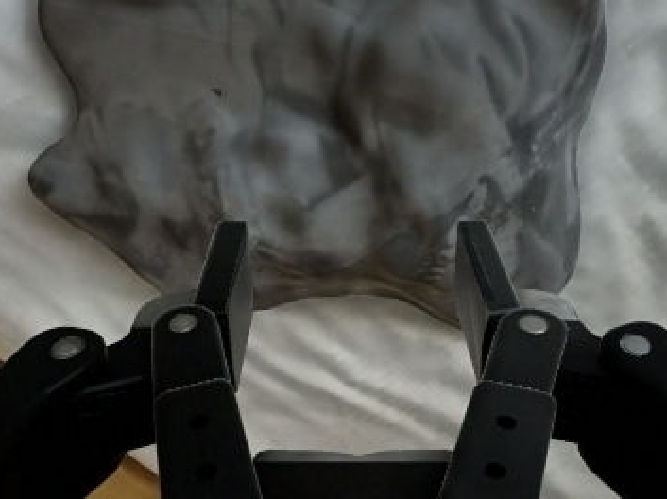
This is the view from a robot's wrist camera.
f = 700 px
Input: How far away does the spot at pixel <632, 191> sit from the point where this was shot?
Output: Roughly 0.401 m.
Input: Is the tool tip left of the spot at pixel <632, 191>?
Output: Yes
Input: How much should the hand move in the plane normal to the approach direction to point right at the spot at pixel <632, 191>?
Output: Shift 0.155 m right and 0.092 m down.
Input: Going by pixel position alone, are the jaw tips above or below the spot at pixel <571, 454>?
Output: In the 2D image, the jaw tips are above the spot at pixel <571, 454>.
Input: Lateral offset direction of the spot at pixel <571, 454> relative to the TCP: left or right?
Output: For the spot at pixel <571, 454>, it's right.
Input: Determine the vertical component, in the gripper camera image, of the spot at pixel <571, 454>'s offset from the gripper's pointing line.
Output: Nudge it 0.328 m down.
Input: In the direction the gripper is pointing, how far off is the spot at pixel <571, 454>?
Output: I'd say 0.231 m.
